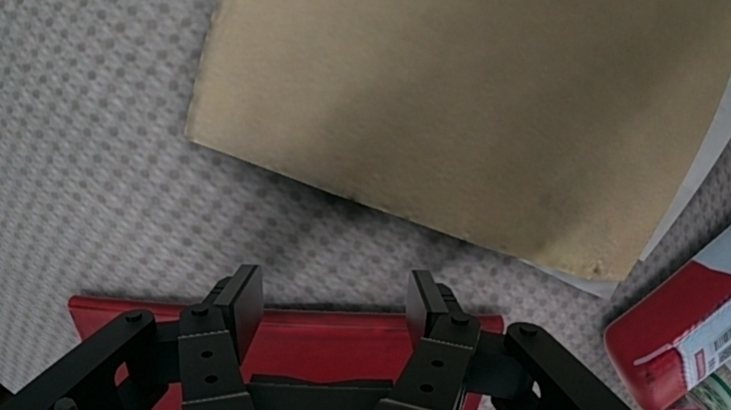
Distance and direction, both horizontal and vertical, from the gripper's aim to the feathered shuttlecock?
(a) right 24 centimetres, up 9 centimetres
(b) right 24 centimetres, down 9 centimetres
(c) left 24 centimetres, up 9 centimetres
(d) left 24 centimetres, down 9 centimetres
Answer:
b
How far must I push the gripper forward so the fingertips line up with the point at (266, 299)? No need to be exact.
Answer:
3 centimetres
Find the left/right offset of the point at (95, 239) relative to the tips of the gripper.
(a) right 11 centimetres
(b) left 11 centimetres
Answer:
b
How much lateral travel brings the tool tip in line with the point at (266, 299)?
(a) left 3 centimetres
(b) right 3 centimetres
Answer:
a
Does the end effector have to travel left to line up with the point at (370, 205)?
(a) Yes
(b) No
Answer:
b
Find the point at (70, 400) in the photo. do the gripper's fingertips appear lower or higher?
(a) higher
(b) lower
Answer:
a
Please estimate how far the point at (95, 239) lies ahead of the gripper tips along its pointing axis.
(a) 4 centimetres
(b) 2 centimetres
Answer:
b
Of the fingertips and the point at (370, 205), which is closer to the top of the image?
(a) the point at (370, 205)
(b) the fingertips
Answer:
a
